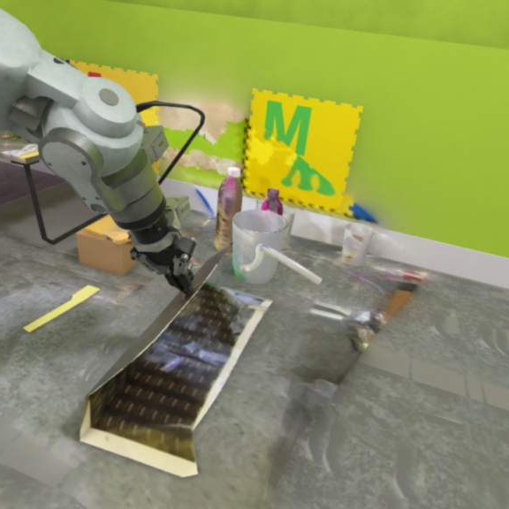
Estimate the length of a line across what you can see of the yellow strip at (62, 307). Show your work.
True size ≈ 15.9 cm
Endpoints: (27, 331), (94, 287)
Size in pixels = sqrt((94 - 27)^2 + (331 - 287)^2) = 80 px
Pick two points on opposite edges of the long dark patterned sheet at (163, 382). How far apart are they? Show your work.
True size ≈ 37.8 cm
Endpoints: (130, 459), (221, 250)
Size in pixels = sqrt((221 - 130)^2 + (459 - 250)^2) = 228 px
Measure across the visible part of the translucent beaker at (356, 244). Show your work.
True size ≈ 6.7 cm
Endpoints: (343, 241), (369, 247)
Size in pixels = sqrt((369 - 343)^2 + (247 - 241)^2) = 27 px
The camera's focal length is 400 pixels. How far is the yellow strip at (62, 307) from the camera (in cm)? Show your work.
Distance from the camera = focal length * true size / size in pixels = 400 * 15.9 / 80 = 79.5 cm
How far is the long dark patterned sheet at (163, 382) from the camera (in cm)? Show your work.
Distance from the camera = focal length * true size / size in pixels = 400 * 37.8 / 228 = 66.3 cm
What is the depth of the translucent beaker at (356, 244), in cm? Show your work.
Distance from the camera = focal length * true size / size in pixels = 400 * 6.7 / 27 = 99.3 cm
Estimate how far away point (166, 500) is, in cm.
49.4
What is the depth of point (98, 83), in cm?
38.8
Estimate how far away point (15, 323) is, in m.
0.735
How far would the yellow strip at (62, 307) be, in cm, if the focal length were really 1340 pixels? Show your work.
Distance from the camera = focal length * true size / size in pixels = 1340 * 15.9 / 80 = 266.3 cm
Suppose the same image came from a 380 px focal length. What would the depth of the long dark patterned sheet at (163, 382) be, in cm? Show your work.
Distance from the camera = focal length * true size / size in pixels = 380 * 37.8 / 228 = 63.0 cm
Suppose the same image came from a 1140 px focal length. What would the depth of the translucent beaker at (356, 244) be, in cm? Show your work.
Distance from the camera = focal length * true size / size in pixels = 1140 * 6.7 / 27 = 282.9 cm
